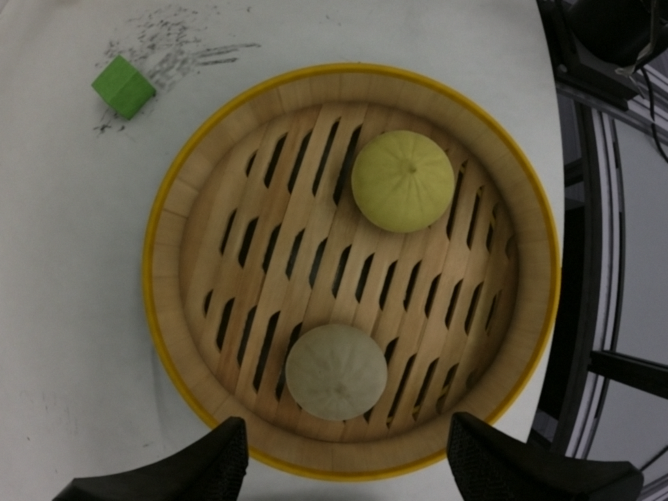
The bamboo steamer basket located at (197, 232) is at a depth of 181 mm.
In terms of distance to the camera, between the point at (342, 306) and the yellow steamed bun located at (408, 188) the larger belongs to the point at (342, 306).
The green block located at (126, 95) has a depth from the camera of 190 mm.
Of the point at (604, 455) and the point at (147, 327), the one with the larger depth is the point at (604, 455).
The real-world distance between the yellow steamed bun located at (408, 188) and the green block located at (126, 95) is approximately 212 mm.
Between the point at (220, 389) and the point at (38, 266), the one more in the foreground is the point at (220, 389).
